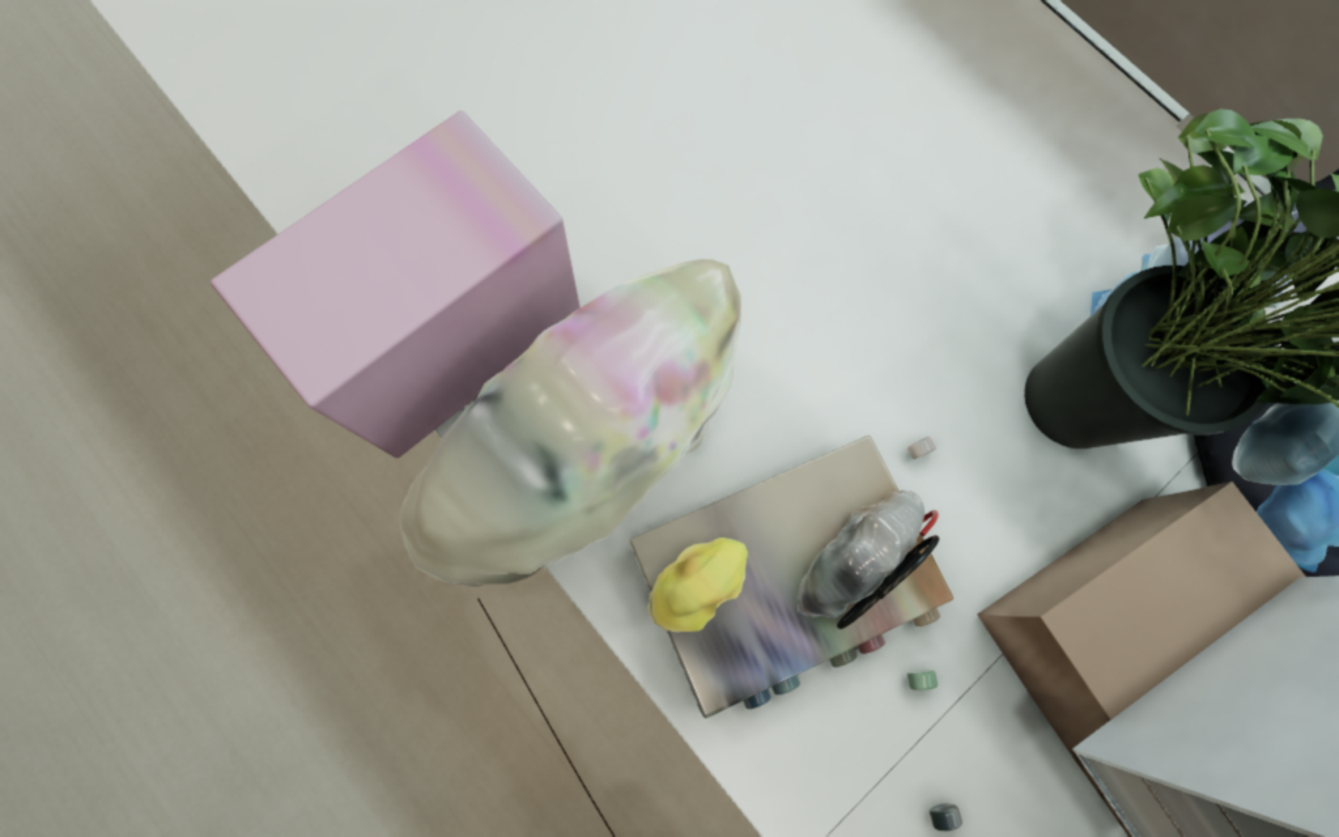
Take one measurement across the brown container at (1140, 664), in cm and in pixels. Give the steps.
Physical size ~ 19.5 cm
Edges: (1051, 727), (1291, 559)
Size in the image = sqrt((1291 - 1051)**2 + (727 - 559)**2) = 293 px
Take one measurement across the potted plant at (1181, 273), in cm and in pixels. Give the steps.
Physical size ~ 20.6 cm
Edges: (1181, 132), (1181, 433)
Size in the image = 433 - 132 = 301 px
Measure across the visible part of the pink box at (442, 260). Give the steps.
Physical size ~ 18.8 cm
Edges: (288, 381), (535, 188)
Size in the image = sqrt((535 - 288)**2 + (381 - 188)**2) = 313 px
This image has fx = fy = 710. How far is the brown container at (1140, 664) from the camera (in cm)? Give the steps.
Depth = focal length * physical size / size in the image = 710 * 19.5 / 293 = 47.3 cm
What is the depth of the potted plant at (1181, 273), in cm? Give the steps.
Depth = focal length * physical size / size in the image = 710 * 20.6 / 301 = 48.6 cm
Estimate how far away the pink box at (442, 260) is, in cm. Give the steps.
Depth = focal length * physical size / size in the image = 710 * 18.8 / 313 = 42.6 cm
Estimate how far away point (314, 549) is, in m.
1.264
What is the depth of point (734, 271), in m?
0.613
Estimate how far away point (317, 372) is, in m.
0.413
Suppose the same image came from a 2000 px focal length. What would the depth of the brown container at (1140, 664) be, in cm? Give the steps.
Depth = focal length * physical size / size in the image = 2000 * 19.5 / 293 = 133.1 cm
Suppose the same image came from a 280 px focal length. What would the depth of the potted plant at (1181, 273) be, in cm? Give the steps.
Depth = focal length * physical size / size in the image = 280 * 20.6 / 301 = 19.2 cm
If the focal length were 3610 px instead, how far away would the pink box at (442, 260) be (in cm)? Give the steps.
Depth = focal length * physical size / size in the image = 3610 * 18.8 / 313 = 216.8 cm
